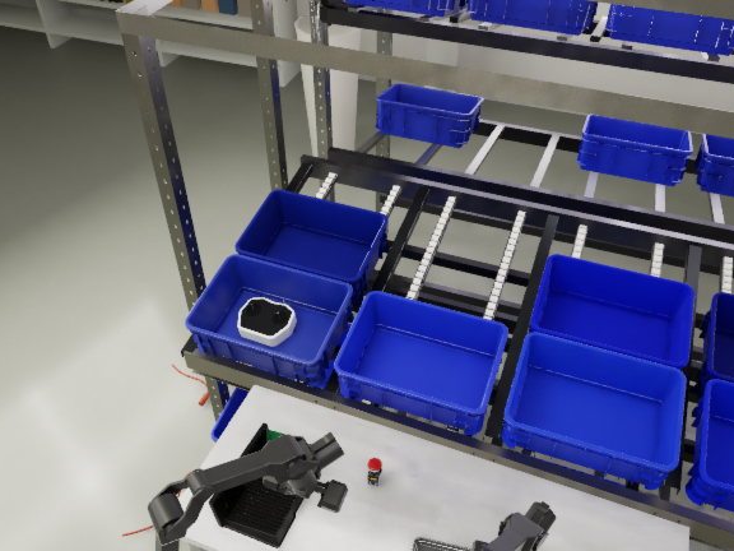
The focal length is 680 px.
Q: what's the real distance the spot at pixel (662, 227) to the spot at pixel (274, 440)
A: about 1.76 m
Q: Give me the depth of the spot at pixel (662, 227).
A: about 2.49 m
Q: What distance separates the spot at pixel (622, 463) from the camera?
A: about 1.68 m
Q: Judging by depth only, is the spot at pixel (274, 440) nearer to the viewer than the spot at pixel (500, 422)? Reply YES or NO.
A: YES
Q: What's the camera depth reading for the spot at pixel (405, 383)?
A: about 1.97 m
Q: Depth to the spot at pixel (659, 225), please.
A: about 2.48 m
